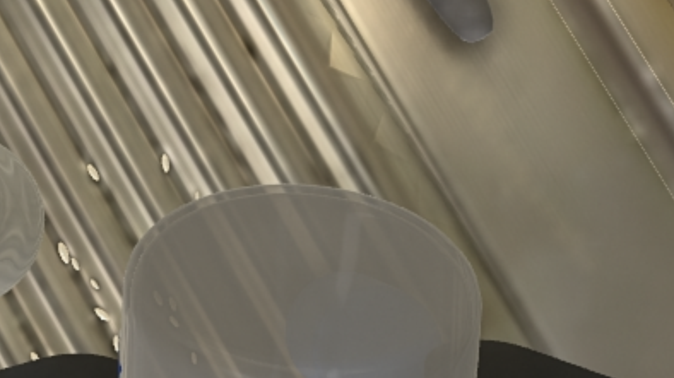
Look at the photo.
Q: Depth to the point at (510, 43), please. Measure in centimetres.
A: Its depth is about 35.3cm.
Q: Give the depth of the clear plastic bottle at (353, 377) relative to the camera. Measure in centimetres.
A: Somewhere near 13.3cm.
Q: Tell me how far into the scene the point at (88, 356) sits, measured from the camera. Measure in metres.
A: Roughly 0.184m.
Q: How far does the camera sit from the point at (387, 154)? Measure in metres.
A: 0.346m, roughly.
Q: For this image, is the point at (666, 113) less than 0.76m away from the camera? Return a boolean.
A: True
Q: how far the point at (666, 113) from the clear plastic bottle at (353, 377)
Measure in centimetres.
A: Just about 24.1cm.
